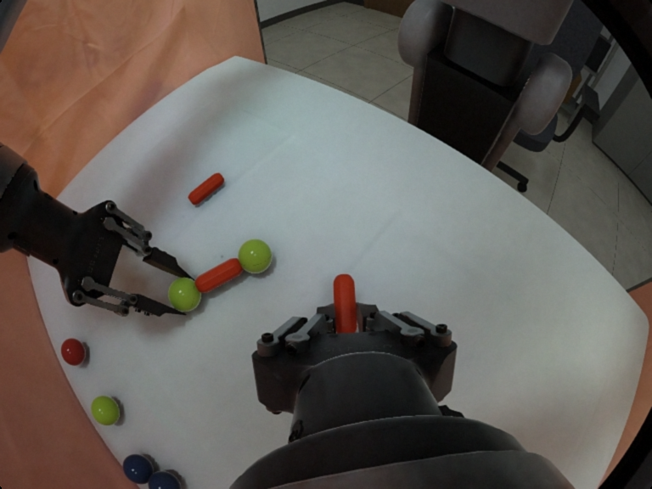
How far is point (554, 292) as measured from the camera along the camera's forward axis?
0.864ft

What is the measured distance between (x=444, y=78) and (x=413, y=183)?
0.669ft

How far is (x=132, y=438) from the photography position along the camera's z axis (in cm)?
20.2

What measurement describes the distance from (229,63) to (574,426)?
838 mm

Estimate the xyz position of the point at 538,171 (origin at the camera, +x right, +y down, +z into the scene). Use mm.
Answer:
(1268, -433, 1293)

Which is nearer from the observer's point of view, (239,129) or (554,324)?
(554,324)

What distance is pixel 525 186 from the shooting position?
46.33 inches

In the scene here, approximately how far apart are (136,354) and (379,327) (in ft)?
0.886

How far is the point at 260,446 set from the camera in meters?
0.209

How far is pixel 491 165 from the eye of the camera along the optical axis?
0.455m

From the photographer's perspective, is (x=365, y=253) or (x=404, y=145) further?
(x=404, y=145)

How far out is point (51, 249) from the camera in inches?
5.20

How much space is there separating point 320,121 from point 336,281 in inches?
10.26

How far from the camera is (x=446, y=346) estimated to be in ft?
0.360

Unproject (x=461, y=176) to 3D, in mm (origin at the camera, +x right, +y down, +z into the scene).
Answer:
(181, -91, 337)

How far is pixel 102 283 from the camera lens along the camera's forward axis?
6.82 inches

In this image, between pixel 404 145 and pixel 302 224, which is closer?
pixel 302 224
